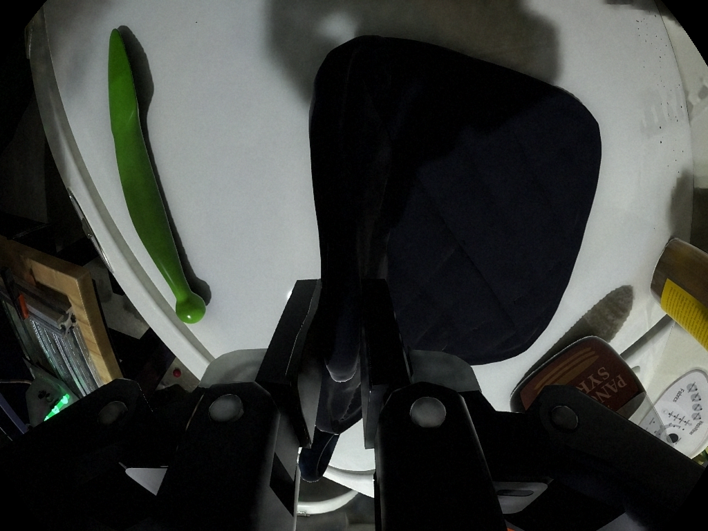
how far the green plastic utensil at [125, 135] from gripper fingers
[a] 23.1 cm [b] 4.3 cm [c] 7.5 cm [d] 13.2 cm
=> [d]
